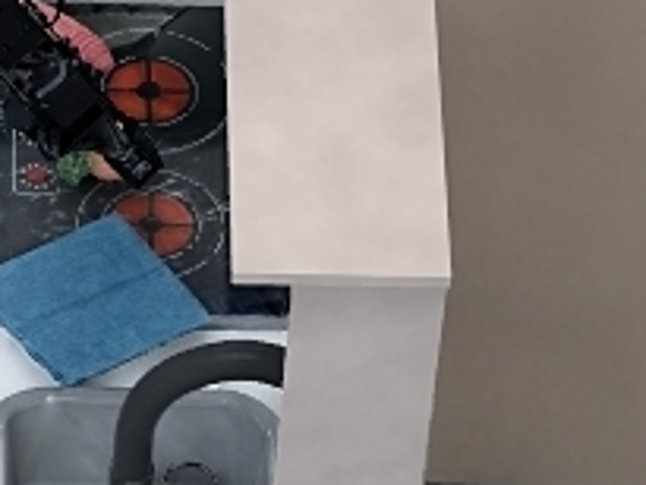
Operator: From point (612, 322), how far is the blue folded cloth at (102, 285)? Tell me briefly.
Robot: About 0.75 metres.
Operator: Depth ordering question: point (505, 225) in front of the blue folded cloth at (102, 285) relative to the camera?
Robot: no
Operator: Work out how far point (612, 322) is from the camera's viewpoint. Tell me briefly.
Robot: About 4.04 metres from the camera.
